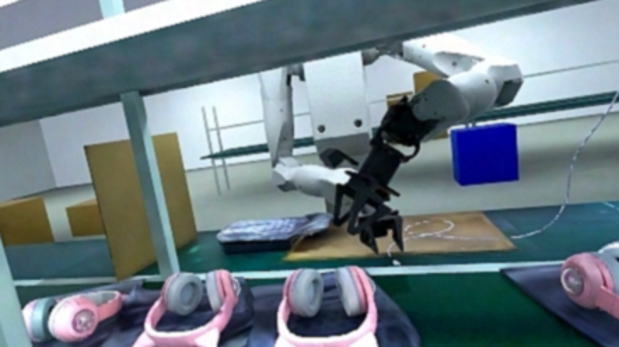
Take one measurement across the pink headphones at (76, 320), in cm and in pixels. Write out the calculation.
Physical size ≈ 9.1 cm
Edge pixels: (74, 295), (79, 340)
Apparent size = √((79 − 74)² + (340 − 295)²) = 45 px
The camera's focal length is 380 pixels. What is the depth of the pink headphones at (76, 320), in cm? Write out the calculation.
Distance = focal length × physical size / apparent size = 380 × 9.1 / 45 = 76.8 cm
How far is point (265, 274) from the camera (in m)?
0.970
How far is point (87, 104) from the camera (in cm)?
102.5
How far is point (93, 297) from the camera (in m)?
0.932
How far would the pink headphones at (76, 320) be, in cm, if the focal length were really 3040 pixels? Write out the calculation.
Distance = focal length × physical size / apparent size = 3040 × 9.1 / 45 = 614.8 cm
